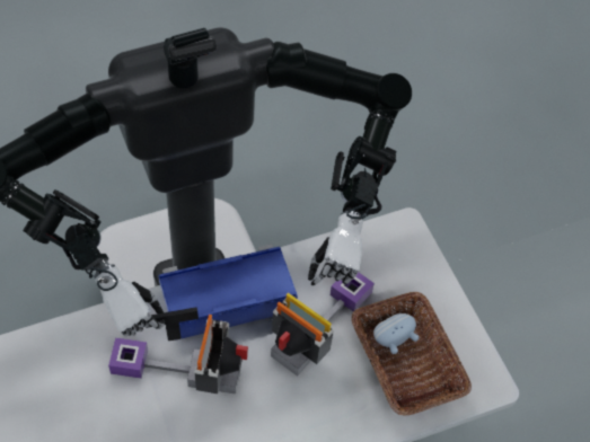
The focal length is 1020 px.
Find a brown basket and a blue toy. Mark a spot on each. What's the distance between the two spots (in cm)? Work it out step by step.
Brown basket: at (424, 345), depth ≈ 246.4 cm
Blue toy: at (397, 325), depth ≈ 242.3 cm
Difference in the image plane ≈ 8.7 cm
Depth difference = 246.4 − 242.3 = 4.1 cm
Straight-line distance = √(difference in the image plane² + depth difference²) = √(8.7² + 4.1²) = 9.6 cm
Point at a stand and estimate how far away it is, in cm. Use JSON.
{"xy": [290, 341], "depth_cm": 232.5}
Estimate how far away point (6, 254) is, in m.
3.526
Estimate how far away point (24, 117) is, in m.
3.825
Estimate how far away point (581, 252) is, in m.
3.541
